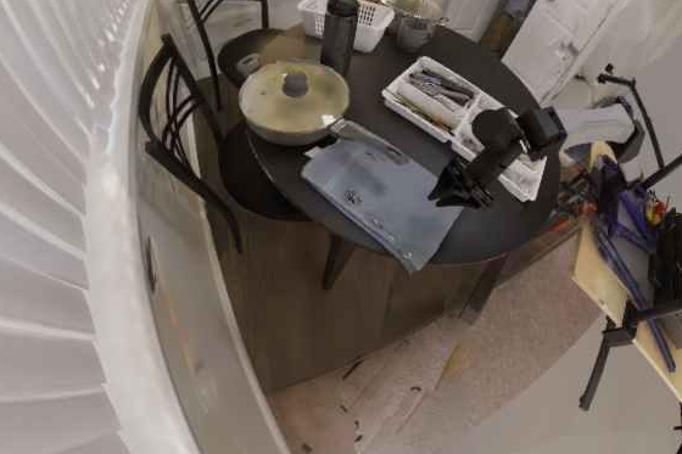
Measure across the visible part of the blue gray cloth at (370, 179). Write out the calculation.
Actual size ≈ 33.6 cm
Edges: (330, 144), (441, 240)
Size in pixels = √((441 − 330)² + (240 − 144)²) = 147 px
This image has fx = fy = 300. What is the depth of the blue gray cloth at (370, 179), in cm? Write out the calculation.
Distance = focal length × actual size / size in pixels = 300 × 33.6 / 147 = 68.6 cm
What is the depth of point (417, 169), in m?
0.686
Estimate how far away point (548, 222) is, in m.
1.012
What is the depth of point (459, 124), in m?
0.737
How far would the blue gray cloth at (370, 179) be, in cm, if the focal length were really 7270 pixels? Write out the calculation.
Distance = focal length × actual size / size in pixels = 7270 × 33.6 / 147 = 1661.7 cm
